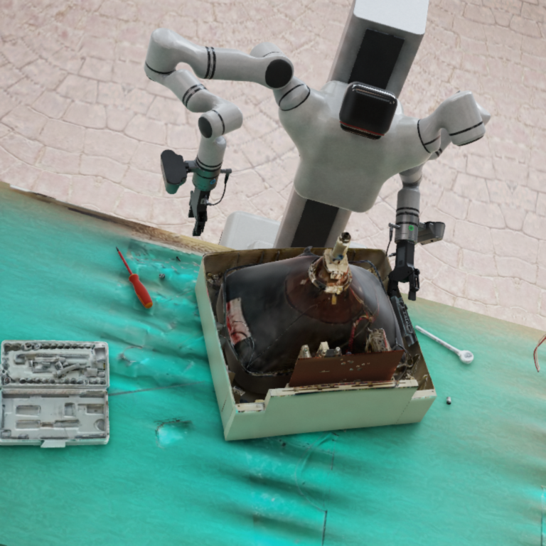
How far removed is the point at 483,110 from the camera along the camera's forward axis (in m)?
2.458

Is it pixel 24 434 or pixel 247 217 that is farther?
pixel 247 217

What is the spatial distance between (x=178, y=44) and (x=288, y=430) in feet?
2.899

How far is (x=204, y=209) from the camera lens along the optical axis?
7.371 feet

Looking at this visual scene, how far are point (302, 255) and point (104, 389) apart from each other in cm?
55.6

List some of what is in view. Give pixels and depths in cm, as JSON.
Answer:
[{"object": "grey socket case", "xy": [52, 402], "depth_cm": 216.1}, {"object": "red screwdriver", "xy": [138, 290], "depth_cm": 238.2}, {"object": "white wrench", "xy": [469, 357], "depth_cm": 247.7}, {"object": "dark bracket", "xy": [406, 324], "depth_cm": 235.4}]

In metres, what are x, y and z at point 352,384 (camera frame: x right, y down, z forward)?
(0.173, 0.245, 2.159)

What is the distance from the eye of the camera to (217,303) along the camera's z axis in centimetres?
236.1

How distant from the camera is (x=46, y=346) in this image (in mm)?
2245

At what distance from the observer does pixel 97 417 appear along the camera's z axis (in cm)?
216.5

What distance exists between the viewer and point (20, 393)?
2154 mm

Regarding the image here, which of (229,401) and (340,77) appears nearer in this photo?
(229,401)

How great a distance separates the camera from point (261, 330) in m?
2.217

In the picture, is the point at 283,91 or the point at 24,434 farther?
the point at 283,91

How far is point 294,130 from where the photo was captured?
7.483ft

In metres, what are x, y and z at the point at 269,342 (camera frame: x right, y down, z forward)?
(-0.007, 0.155, 2.202)

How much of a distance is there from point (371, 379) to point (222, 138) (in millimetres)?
624

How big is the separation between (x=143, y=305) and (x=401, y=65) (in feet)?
2.726
